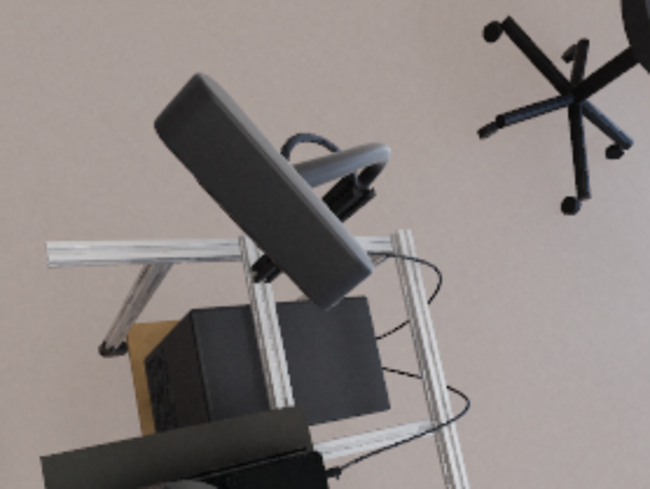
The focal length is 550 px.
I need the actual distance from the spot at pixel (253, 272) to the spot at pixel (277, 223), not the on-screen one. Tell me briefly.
I get 411 millimeters.
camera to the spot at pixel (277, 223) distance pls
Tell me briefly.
It's roughly 194 millimeters from the lens.
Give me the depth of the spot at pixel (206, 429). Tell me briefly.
It's about 497 millimeters away.
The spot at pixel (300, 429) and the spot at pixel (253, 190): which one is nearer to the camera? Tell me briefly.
The spot at pixel (253, 190) is nearer.
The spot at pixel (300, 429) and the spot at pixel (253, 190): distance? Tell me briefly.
About 407 millimeters.
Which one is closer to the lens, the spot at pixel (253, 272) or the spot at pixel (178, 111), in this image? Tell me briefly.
That would be the spot at pixel (178, 111).
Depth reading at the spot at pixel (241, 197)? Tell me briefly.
Estimated at 193 millimeters.
